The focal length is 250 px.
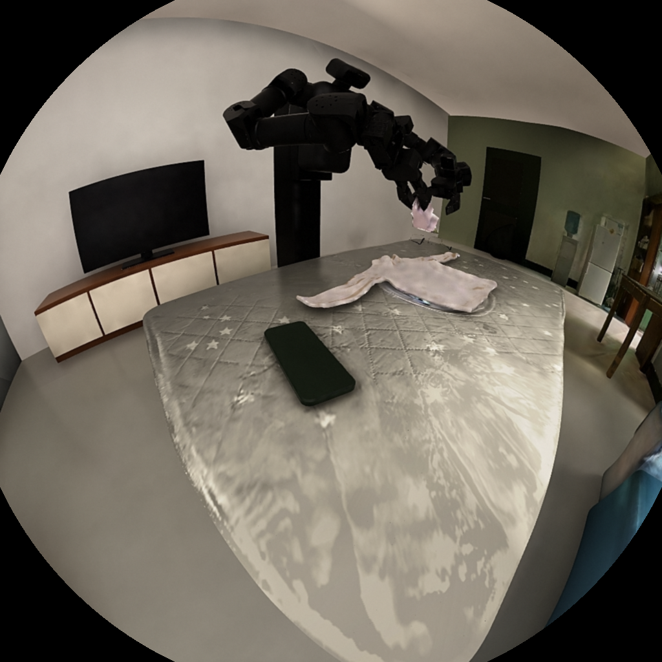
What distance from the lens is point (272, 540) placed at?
13.9 centimetres

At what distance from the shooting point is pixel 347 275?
60.3 centimetres

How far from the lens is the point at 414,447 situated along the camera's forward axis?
21.4 cm

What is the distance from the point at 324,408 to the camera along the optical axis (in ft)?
0.842

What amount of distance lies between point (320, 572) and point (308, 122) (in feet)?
2.062

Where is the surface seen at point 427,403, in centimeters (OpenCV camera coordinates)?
(10.8, 8.1, 26.3)

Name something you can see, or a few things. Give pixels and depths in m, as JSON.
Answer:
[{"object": "beige shirt", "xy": [450, 289], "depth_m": 0.545}, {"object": "dark green phone", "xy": [320, 368], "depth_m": 0.295}, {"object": "crumpled plastic packet", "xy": [427, 221], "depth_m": 0.603}]

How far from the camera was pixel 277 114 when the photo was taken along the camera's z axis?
82.0 centimetres

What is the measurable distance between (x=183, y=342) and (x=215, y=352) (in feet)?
0.230

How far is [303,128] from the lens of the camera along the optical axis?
1.252 feet

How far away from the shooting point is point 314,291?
511 millimetres

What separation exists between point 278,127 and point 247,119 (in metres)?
0.086

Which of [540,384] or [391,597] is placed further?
[540,384]

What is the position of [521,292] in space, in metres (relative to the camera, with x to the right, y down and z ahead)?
(0.560, -0.113, 0.589)

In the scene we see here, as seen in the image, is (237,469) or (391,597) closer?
(391,597)

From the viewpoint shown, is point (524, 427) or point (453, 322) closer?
point (524, 427)

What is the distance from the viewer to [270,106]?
0.498 meters

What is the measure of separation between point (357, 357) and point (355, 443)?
13.3 centimetres
